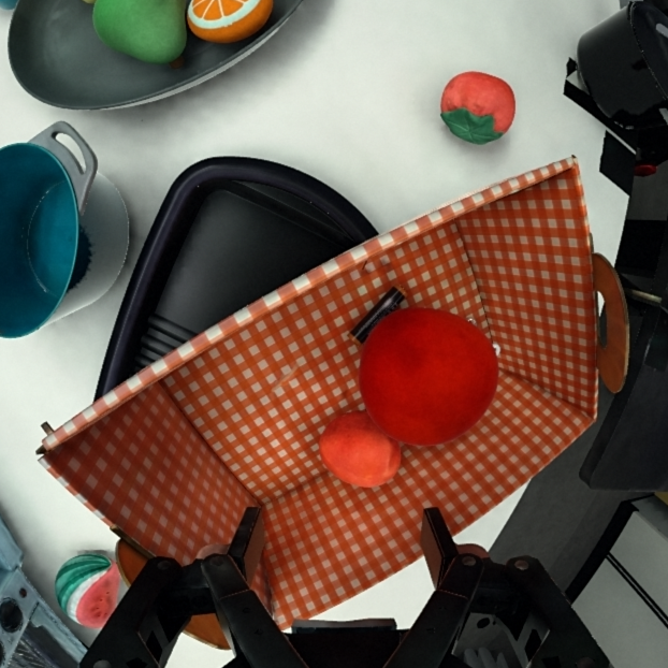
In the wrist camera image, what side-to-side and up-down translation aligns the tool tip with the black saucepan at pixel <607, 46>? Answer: Approximately 21.3 cm right and 31.9 cm up.
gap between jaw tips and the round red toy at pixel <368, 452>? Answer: I estimate 5.1 cm.
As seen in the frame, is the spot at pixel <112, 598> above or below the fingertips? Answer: The spot at pixel <112, 598> appears below the fingertips in the frame.
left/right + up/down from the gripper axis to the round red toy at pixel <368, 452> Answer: To line the gripper up with the round red toy at pixel <368, 452> in its own frame, it should move 1.6 cm right and 1.3 cm up.
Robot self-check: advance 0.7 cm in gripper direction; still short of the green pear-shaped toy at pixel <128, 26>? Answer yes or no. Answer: Yes.
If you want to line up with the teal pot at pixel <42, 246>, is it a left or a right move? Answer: Left for the teal pot at pixel <42, 246>.
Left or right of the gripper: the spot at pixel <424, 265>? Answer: From what I can see, right.
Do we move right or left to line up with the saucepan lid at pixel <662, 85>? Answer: Right, no doubt.
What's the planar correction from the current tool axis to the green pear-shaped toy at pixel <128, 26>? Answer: Needs 13.1 cm left and 27.9 cm up to point at the green pear-shaped toy at pixel <128, 26>.
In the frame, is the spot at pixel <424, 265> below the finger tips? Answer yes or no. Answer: No.
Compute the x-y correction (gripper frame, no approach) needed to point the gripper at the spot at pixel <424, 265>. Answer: To line the gripper up with the spot at pixel <424, 265> in its own frame, it should move 5.3 cm right and 12.1 cm up.
